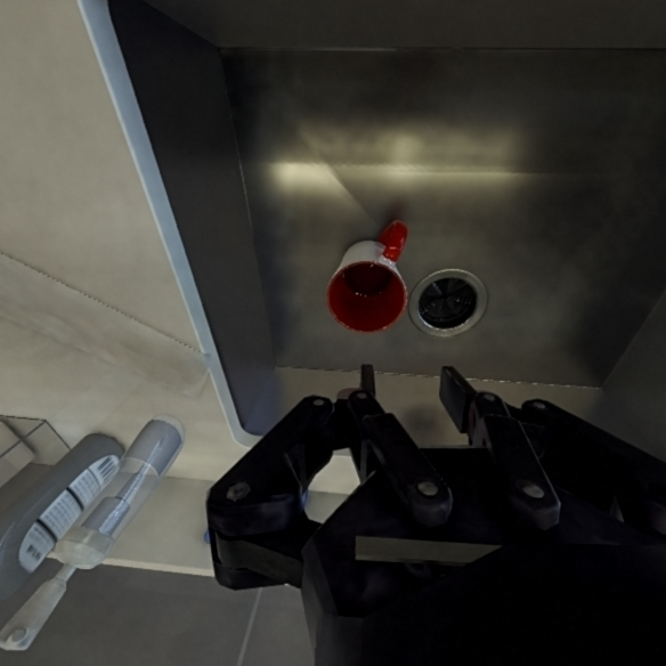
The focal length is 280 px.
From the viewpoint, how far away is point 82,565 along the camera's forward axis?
0.274 m

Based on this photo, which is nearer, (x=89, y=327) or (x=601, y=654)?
(x=601, y=654)

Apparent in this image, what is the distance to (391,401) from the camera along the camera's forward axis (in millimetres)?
432

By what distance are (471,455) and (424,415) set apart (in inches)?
13.56

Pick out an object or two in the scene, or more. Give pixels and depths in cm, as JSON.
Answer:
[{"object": "clear soap pump bottle", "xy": [119, 496], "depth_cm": 30.0}, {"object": "flat whitish rectangle", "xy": [50, 299], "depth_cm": 28.8}]

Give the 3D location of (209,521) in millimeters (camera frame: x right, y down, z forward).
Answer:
(-30, 47, 74)

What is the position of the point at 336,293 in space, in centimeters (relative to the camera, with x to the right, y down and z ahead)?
(1.0, -4.7, 34.1)

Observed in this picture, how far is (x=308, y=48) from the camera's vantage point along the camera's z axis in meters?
0.276

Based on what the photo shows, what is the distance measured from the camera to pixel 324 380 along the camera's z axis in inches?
18.98

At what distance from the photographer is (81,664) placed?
30.9cm

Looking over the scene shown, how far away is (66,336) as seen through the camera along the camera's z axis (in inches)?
12.34

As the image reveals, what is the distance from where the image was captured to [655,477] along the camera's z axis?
0.229 feet

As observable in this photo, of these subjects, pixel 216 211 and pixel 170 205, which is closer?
pixel 170 205

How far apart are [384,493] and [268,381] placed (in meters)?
0.431

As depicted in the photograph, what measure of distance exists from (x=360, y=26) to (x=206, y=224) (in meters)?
0.217

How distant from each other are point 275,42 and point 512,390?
544 millimetres

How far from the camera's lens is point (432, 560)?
54 millimetres

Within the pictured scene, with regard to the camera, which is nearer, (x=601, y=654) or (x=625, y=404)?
(x=601, y=654)
